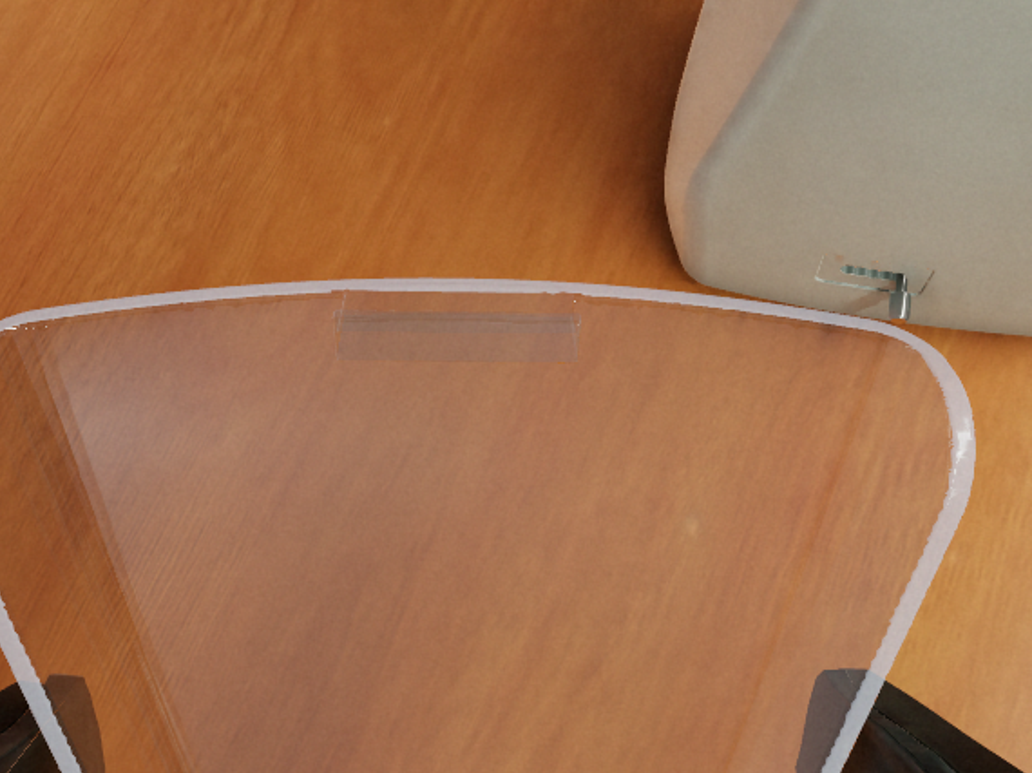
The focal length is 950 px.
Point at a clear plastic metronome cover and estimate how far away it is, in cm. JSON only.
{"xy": [308, 639], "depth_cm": 9.4}
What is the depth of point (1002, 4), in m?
0.146
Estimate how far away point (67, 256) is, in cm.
28.8
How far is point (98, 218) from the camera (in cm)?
29.0
